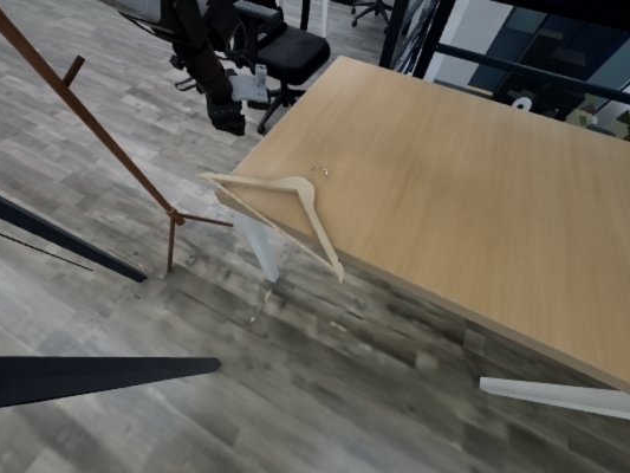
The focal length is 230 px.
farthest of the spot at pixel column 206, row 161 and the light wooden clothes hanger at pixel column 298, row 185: spot at pixel column 206, row 161
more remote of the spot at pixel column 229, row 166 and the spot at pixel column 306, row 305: spot at pixel column 229, row 166
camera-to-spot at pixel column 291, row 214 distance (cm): 56.0
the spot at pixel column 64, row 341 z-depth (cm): 108.2
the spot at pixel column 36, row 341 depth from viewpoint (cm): 107.8
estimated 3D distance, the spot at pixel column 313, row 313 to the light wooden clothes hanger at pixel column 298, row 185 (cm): 79.0
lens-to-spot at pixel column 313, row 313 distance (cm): 117.3
